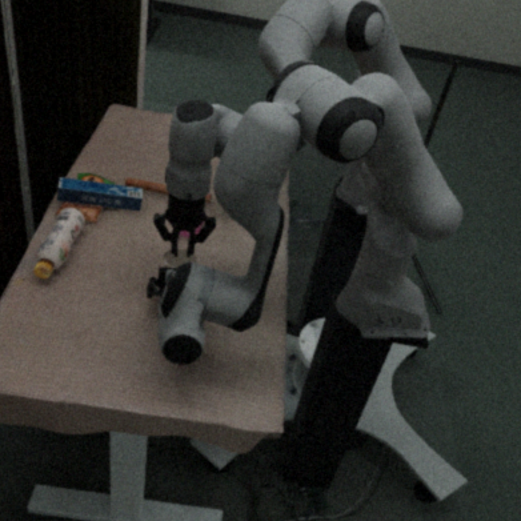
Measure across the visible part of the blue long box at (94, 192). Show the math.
Real size ≈ 20.9 cm
Edges: (58, 188), (142, 199)
Size in the image = √((142 - 58)² + (199 - 188)²) = 85 px
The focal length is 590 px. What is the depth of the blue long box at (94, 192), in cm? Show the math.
Distance from the camera = focal length · real size / size in the image = 590 · 20.9 / 85 = 145.1 cm
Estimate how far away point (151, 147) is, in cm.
184.4
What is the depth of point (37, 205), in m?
2.203
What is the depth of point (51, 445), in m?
1.754
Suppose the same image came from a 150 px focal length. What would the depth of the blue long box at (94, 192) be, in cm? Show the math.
Distance from the camera = focal length · real size / size in the image = 150 · 20.9 / 85 = 36.9 cm
